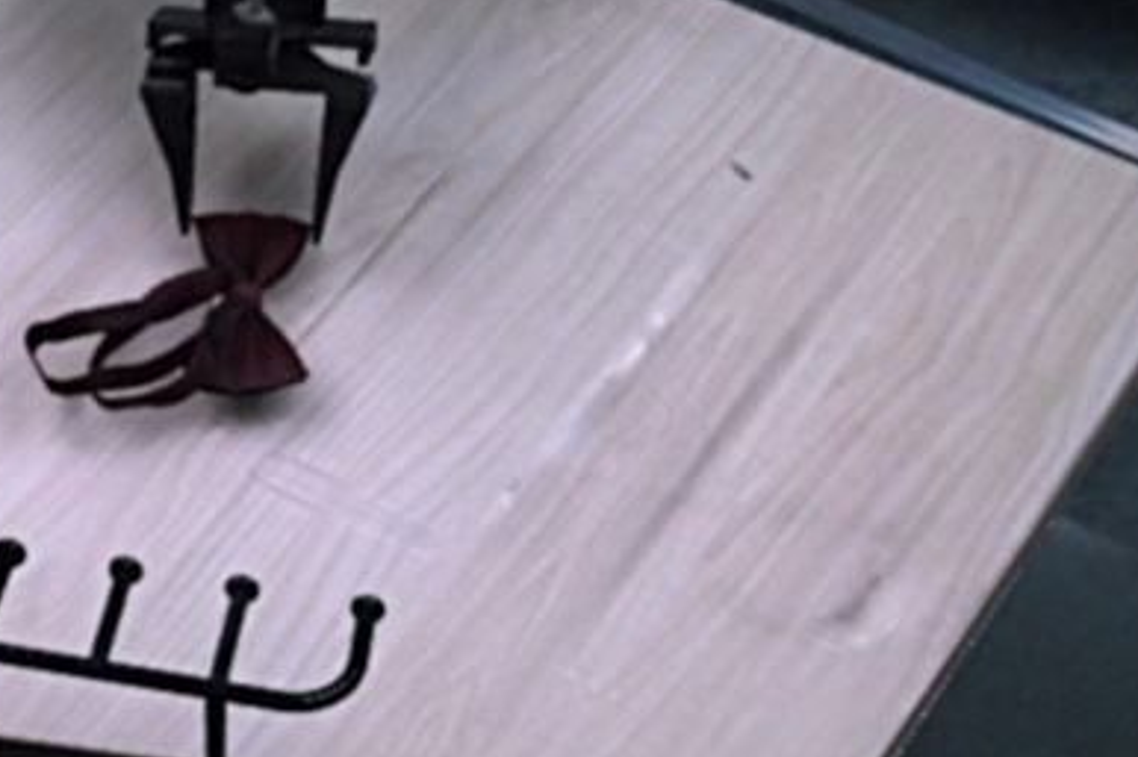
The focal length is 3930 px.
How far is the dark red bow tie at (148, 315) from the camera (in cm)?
179.2
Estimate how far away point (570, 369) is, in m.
1.798
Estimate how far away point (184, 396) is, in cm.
173.2
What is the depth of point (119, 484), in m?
1.738
